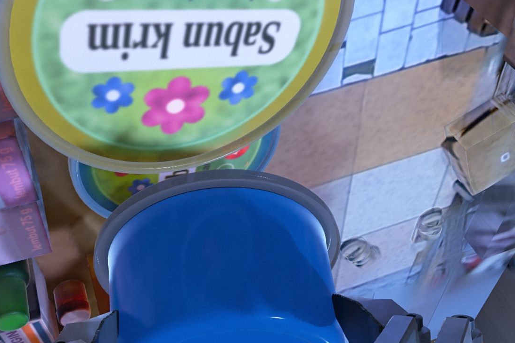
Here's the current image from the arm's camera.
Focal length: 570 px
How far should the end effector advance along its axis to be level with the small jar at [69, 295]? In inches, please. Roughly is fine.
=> Around 9 in forward.
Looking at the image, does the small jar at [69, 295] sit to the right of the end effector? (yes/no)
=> no
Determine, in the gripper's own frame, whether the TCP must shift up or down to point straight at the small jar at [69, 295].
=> Go down.
